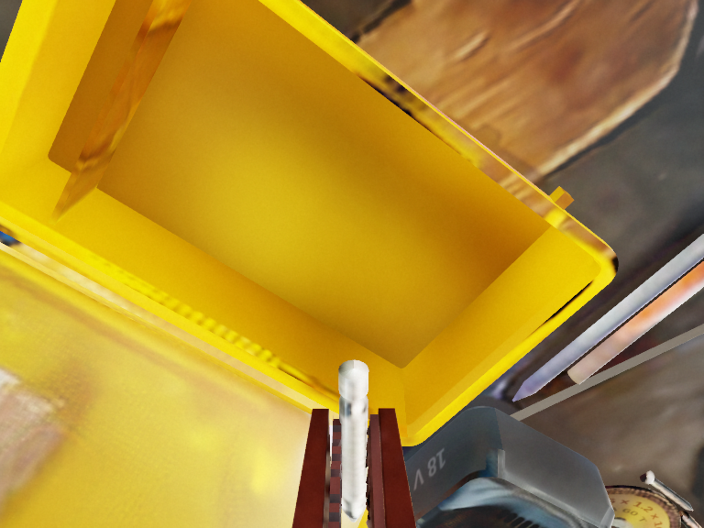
Input: The orange pencil located at <645, 319> farther than the spot at <123, 432> by? In mm, please.
Output: 38 mm
Input: The spot at <589, 355> farther than the spot at <37, 400> by? In mm, please.
Output: 60 mm
Input: The screw located at <654, 481> farther than the grey pencil located at <562, 362> by? In mm, please.
Output: 36 mm
Input: The spot at <482, 242> farther than the spot at <56, 268> by? In mm, please.
Output: 34 mm
Input: Let me know the depth of the spot at <654, 282>. In mm, please.
Output: 204 mm
